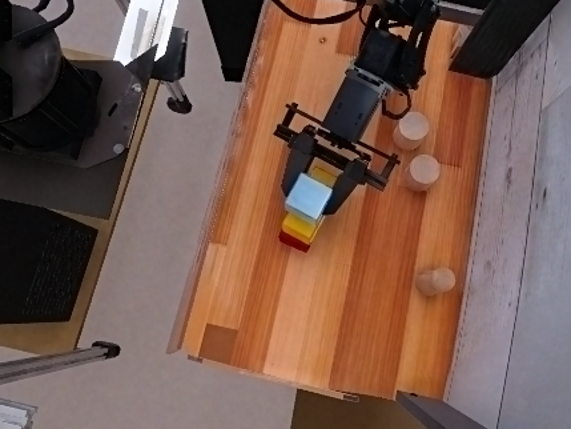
Q: What is the direct line distance between the blue cube seen at (308,196) and the wooden cylinder seen at (425,173)?
1) 13.6 cm
2) 20.4 cm
3) 9.0 cm
A: 1
Q: Please determine whether the wooden cylinder seen at (425,173) is closer to the camera than the point at (332,159).
1) No
2) Yes
A: 1
Q: Need depth of the wooden pin seen at (434,279) from the camera.
1) 22.6 cm
2) 40.2 cm
A: 2
Q: I need to know which of the point at (25,224) and the blue cube seen at (308,196) is farther from the camera.
1) the blue cube seen at (308,196)
2) the point at (25,224)
A: 2
Q: Guess how far the point at (71,247) is from the lens.
1) 76.3 cm
2) 137.2 cm
A: 1
